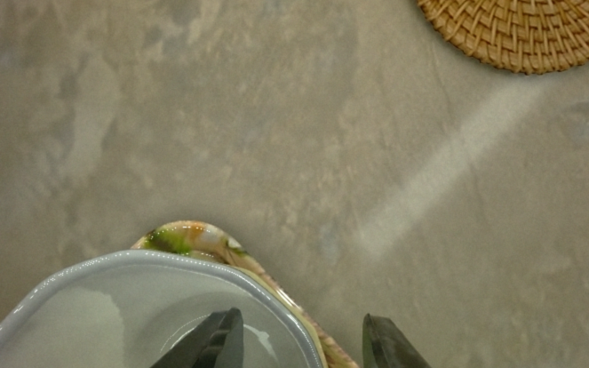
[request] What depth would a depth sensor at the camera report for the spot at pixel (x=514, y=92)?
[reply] The distance between the lens and the spot at pixel (x=514, y=92) is 273 mm.
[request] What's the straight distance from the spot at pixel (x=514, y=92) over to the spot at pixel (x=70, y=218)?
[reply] The direct distance between the spot at pixel (x=514, y=92) and the spot at pixel (x=70, y=218) works out to 179 mm.
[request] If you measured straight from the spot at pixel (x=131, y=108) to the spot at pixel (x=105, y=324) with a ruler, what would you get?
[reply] Measured point to point, the spot at pixel (x=131, y=108) and the spot at pixel (x=105, y=324) are 101 mm apart.
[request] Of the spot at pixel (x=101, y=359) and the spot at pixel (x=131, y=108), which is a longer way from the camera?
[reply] Between the spot at pixel (x=101, y=359) and the spot at pixel (x=131, y=108), the greater distance from the camera belongs to the spot at pixel (x=131, y=108).
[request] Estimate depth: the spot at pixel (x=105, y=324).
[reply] The photo places the spot at pixel (x=105, y=324) at a depth of 208 mm.
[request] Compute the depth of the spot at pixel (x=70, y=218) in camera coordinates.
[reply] In camera coordinates, the spot at pixel (x=70, y=218) has a depth of 274 mm.
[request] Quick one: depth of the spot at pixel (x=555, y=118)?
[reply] Along the camera's viewing axis, the spot at pixel (x=555, y=118) is 270 mm out.
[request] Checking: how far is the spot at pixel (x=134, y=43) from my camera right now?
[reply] In this image, the depth of the spot at pixel (x=134, y=43) is roughly 284 mm.
